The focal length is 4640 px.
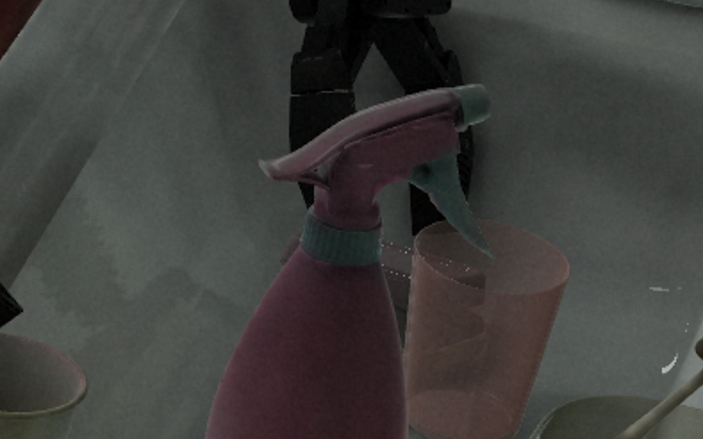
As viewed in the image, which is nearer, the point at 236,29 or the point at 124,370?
the point at 124,370

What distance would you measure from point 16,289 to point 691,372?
421 mm

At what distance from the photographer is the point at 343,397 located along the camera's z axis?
6.075 ft

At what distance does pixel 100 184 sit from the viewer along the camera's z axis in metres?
2.259

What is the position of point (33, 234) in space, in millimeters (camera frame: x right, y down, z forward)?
(-148, 7, 2148)

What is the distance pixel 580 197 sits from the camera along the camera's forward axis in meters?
2.489

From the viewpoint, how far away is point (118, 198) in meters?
2.280

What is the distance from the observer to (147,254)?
230.0cm

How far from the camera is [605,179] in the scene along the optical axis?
97.98 inches

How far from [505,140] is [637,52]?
0.086 meters

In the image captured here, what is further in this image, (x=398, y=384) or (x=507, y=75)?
(x=507, y=75)

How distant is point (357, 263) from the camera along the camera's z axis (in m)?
1.848

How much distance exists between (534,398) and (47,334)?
345 millimetres

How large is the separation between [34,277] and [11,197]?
48mm

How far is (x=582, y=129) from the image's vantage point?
2492 mm

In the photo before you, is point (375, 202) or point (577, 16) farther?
point (577, 16)

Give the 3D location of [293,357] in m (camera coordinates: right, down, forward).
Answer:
(-0.023, 0.055, 1.850)
